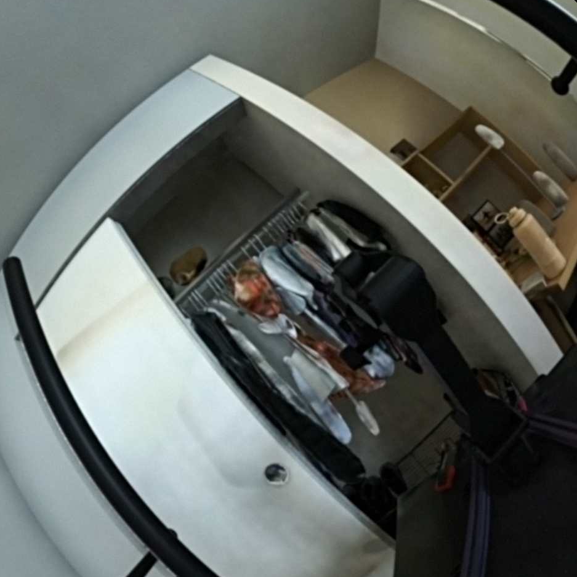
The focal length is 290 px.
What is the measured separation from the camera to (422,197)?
0.791 m

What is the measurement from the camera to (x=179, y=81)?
3.421ft

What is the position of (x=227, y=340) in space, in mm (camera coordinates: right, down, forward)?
(-204, 173, 939)

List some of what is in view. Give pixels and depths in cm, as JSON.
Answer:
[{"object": "beige water bottle", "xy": [539, 249], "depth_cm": 65.5}, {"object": "light blue shirt", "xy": [288, 276], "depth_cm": 97.7}, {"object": "long black garment", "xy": [322, 454], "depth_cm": 70.4}, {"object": "black shoe", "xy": [395, 479], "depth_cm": 82.2}]

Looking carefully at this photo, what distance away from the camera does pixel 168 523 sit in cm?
68.4

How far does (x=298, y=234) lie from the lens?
110.2 centimetres

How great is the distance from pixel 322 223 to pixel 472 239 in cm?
53.6

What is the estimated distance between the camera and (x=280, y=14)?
3.504 ft

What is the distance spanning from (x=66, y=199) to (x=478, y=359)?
6.251 ft

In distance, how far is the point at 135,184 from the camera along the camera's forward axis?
3.107 ft

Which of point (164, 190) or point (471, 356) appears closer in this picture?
point (471, 356)

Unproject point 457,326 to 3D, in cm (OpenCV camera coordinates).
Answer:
(65.5, 14.3, 97.9)

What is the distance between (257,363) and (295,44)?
1792mm

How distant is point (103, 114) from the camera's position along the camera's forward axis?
941mm

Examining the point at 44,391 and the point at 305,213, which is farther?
the point at 305,213

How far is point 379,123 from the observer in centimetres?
167.9

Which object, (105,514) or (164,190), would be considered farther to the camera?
(164,190)

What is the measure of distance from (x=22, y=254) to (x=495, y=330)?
198.0 centimetres
